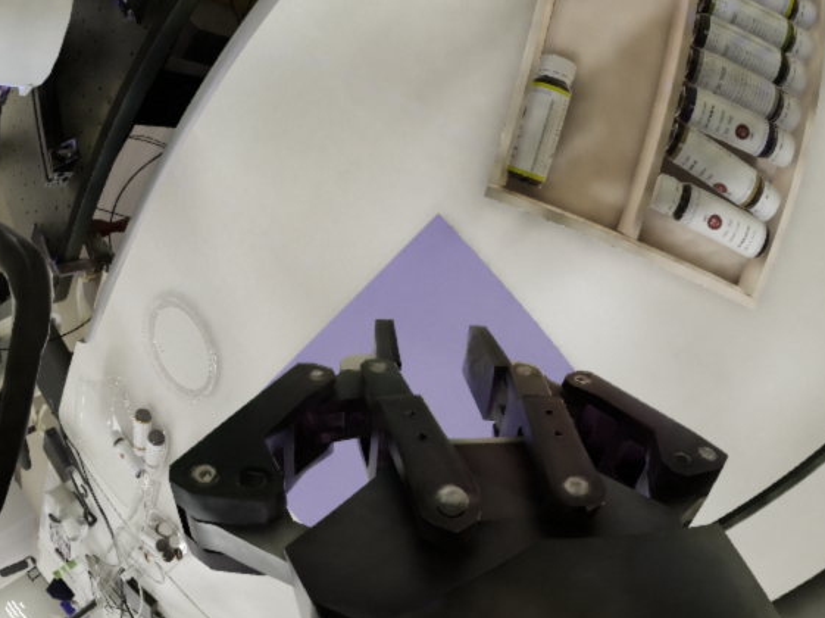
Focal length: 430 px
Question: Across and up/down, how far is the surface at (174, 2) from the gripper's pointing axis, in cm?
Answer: It's 20.2 centimetres left and 23.3 centimetres up in the gripper's frame.

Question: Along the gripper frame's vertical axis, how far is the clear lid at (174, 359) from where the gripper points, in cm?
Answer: The gripper should go 13.8 centimetres down.

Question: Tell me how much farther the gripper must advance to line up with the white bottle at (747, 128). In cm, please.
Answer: Still 2.0 centimetres.

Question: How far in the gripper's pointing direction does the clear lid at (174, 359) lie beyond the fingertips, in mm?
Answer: Roughly 244 millimetres.

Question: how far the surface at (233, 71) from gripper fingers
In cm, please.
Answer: roughly 29.7 centimetres

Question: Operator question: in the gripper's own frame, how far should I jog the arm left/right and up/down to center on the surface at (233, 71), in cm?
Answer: The alignment correction needed for the surface at (233, 71) in the gripper's own frame is 13.5 centimetres left and 15.0 centimetres up.

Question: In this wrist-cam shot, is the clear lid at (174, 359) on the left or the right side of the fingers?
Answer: The clear lid at (174, 359)? left.

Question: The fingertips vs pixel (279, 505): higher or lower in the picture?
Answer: In the picture, the fingertips appear higher than pixel (279, 505).

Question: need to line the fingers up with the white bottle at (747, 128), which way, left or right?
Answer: Easy: right.

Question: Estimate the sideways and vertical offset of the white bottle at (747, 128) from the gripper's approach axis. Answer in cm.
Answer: You'd move 18.7 centimetres right and 10.7 centimetres up.

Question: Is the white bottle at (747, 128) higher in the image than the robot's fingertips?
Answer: Yes.

